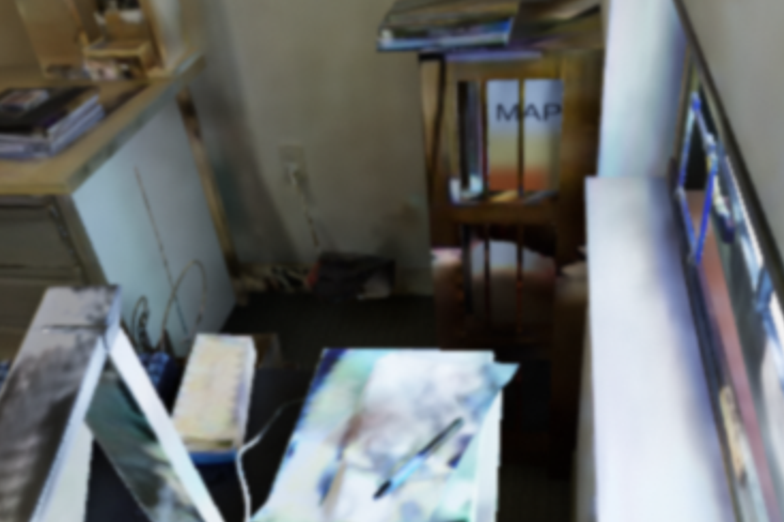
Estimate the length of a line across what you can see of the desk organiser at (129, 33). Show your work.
Real size ~ 16.1 cm
Edge pixels: (118, 11), (118, 80)
Size in pixels = 80 - 11 = 69 px
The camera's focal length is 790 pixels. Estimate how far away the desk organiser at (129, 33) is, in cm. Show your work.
Distance from the camera = focal length * real size / size in pixels = 790 * 16.1 / 69 = 184.3 cm
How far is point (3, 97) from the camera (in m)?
1.75
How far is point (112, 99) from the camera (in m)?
1.87
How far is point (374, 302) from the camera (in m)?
2.46
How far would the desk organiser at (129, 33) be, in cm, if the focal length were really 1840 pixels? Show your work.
Distance from the camera = focal length * real size / size in pixels = 1840 * 16.1 / 69 = 429.3 cm
